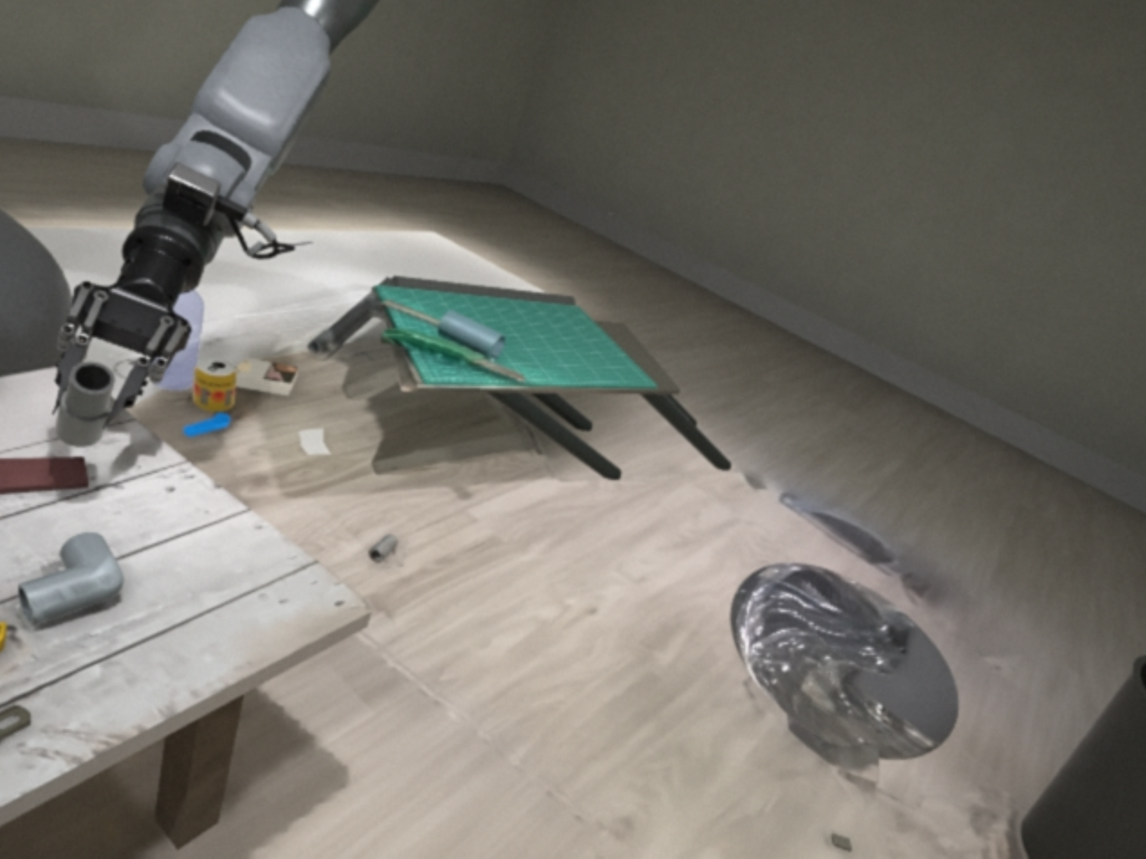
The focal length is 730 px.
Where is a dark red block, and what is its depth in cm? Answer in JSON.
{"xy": [6, 477], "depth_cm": 57.7}
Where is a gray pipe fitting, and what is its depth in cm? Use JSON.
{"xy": [82, 397], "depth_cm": 54.0}
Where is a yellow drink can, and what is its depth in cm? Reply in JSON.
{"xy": [210, 379], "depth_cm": 109.0}
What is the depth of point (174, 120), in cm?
215.7
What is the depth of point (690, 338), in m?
2.308
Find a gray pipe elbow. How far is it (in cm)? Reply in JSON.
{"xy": [83, 567], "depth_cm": 50.2}
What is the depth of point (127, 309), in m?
0.625
